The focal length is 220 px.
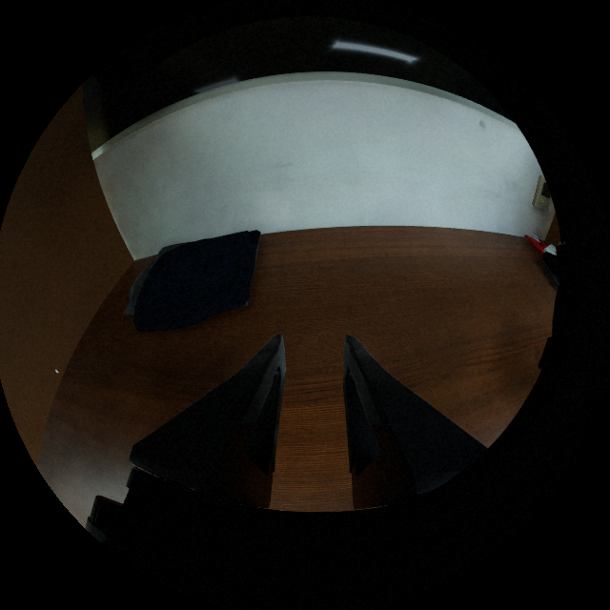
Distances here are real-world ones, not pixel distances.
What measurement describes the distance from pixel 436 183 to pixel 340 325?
458mm

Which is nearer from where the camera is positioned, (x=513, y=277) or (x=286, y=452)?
(x=286, y=452)

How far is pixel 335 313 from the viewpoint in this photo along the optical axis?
31.6 centimetres

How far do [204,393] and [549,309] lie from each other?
2.257 ft

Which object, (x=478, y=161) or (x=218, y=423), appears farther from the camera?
(x=478, y=161)

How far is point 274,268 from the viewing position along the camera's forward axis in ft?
1.341

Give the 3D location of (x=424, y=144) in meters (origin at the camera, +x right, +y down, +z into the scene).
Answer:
(0.279, -0.375, 0.351)

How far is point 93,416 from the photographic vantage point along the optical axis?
193mm

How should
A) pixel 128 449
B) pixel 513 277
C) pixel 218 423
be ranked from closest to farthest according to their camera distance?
pixel 218 423, pixel 128 449, pixel 513 277

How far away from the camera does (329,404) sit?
0.221 metres

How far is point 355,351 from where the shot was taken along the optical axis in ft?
0.267

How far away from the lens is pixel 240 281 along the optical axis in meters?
0.363

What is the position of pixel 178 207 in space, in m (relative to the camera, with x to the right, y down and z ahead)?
(-0.320, -0.247, 0.444)

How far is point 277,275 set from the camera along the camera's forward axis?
15.37 inches

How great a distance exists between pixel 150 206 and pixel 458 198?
2.740ft

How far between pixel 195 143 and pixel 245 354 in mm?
455

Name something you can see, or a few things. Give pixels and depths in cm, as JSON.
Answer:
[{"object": "dark blue folded cloth", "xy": [207, 271], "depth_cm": 39.1}, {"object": "grey folded cloth", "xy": [142, 278], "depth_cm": 41.3}]

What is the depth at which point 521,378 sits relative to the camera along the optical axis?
18.9cm
